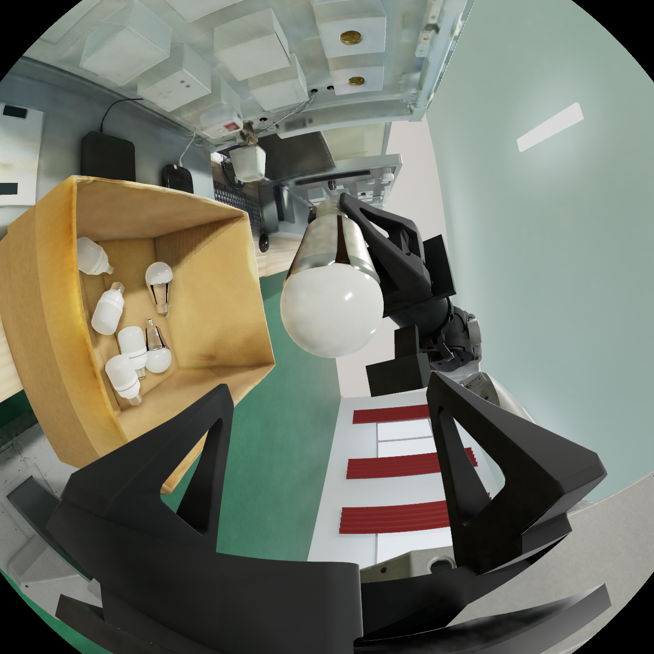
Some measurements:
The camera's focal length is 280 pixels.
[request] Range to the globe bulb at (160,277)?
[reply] 48cm
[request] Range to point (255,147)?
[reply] 49cm
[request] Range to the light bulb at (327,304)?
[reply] 13cm
